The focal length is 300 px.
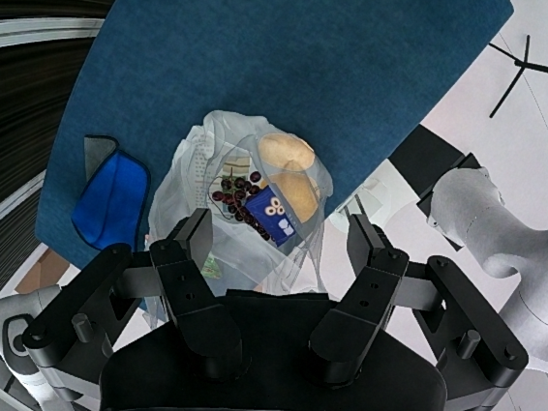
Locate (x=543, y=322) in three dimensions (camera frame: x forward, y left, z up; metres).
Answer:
(0.266, -0.360, -0.159)

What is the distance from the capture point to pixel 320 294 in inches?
3.46

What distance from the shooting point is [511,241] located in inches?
14.10

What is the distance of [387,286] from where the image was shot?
80 millimetres

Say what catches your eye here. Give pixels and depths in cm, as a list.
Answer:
- blue cloth (96, 209): 62.3 cm
- grey cloth (106, 145): 55.4 cm

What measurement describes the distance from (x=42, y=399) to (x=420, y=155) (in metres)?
0.97

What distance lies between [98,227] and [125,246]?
66.1cm

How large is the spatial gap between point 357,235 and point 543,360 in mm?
398

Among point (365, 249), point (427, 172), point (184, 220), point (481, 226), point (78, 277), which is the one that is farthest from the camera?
point (427, 172)

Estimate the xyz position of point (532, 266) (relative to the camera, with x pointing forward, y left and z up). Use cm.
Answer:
(29.7, -35.3, -8.5)

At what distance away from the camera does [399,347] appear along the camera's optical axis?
65mm

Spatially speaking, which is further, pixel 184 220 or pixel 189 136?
pixel 189 136

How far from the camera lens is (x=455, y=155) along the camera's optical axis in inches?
22.25

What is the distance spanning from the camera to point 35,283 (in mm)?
1265

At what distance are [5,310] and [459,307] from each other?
611 millimetres

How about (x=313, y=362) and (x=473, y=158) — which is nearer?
(x=313, y=362)

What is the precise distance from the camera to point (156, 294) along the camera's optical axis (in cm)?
10.8

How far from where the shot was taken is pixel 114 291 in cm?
10.4
